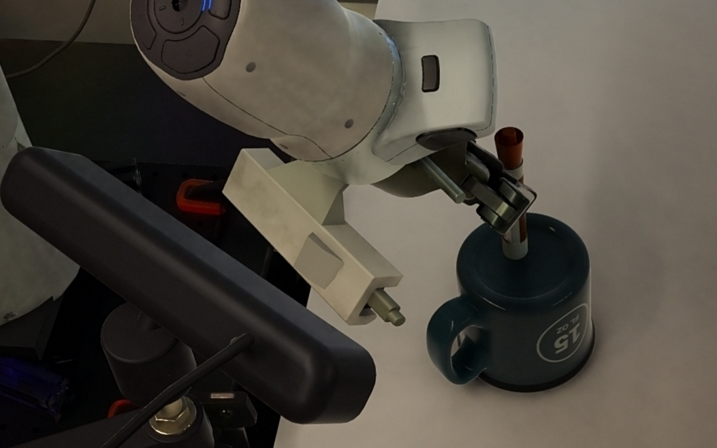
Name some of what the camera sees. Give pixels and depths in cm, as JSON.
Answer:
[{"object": "dark blue mug", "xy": [507, 342], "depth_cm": 107.6}]

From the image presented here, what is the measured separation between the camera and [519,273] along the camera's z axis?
1074mm

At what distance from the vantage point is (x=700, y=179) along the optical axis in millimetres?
1234

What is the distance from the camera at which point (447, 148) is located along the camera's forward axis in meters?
0.90

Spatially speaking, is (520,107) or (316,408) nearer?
(316,408)

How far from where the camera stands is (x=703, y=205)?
1.22 metres

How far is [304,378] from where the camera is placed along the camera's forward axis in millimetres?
504

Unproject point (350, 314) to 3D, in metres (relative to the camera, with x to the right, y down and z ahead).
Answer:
(-0.005, 0.051, 0.867)

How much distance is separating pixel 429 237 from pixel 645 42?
28.8 centimetres

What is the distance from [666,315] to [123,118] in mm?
500

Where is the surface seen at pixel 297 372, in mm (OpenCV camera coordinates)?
(-20, 50, 506)

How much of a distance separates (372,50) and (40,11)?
1.17 m

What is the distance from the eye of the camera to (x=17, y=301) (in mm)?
1116

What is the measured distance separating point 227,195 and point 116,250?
390 mm

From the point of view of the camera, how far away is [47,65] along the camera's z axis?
1.38 meters

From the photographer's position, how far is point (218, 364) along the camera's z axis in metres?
0.49

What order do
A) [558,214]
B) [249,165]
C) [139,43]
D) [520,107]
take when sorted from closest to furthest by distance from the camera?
[139,43], [249,165], [558,214], [520,107]

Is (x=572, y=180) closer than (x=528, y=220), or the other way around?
(x=528, y=220)
